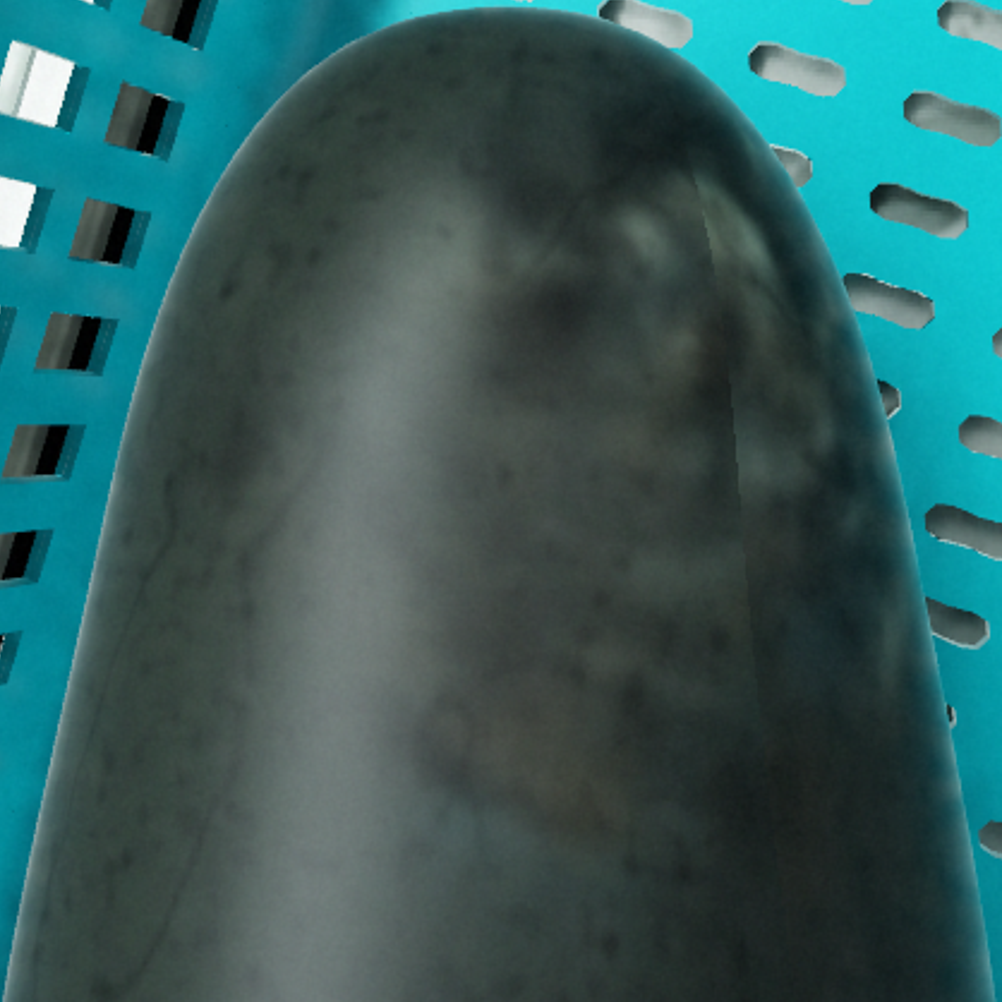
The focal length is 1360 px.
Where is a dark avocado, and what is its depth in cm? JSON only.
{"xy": [571, 895], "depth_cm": 6.0}
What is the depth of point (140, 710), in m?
0.07
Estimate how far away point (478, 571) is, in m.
0.06
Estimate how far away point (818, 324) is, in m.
0.07
